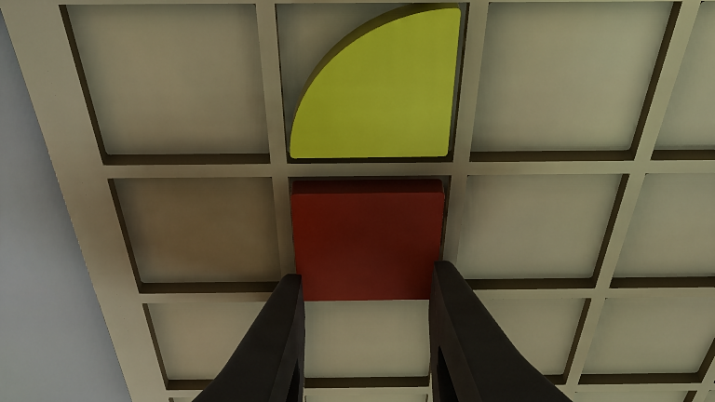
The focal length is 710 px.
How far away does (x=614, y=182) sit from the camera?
0.12m

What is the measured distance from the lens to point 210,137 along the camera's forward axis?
4.47 inches

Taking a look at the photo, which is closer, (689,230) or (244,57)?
(244,57)

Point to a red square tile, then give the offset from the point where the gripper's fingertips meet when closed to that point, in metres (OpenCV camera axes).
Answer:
[357,257], offset (-0.002, -0.007, -0.007)

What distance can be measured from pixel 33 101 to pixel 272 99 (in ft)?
0.12

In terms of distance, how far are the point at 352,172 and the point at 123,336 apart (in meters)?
0.06

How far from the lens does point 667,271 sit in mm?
135

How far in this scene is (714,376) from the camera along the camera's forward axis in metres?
0.15

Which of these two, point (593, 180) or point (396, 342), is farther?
point (396, 342)

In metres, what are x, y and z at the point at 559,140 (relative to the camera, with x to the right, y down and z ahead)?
(0.033, -0.010, 0.115)

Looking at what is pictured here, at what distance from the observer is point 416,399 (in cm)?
15.9

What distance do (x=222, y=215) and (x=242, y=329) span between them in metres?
0.03

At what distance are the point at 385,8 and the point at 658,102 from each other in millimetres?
44

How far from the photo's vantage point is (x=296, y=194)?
114 mm

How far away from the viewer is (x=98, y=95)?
108 mm

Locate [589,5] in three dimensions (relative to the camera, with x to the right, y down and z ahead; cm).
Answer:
(3.3, -2.8, 10.1)

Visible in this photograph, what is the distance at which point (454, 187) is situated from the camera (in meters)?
0.12

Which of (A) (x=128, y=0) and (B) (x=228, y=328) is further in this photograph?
(B) (x=228, y=328)

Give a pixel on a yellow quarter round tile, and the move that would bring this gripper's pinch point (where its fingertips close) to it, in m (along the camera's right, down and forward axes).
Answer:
(398,68), offset (0.004, -0.036, -0.028)
